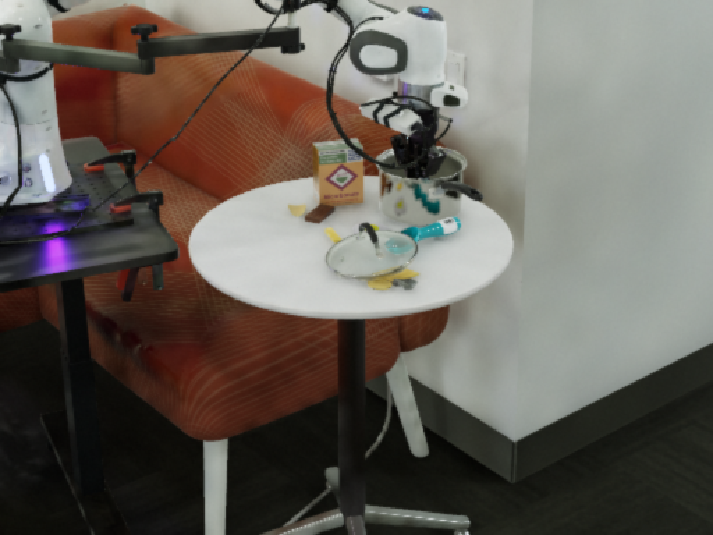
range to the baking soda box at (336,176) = 2.97 meters.
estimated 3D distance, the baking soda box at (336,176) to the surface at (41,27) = 0.64 meters.
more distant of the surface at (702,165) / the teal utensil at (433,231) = The surface at (702,165).
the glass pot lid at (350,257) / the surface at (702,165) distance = 1.11 meters.
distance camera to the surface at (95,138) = 3.26 meters.
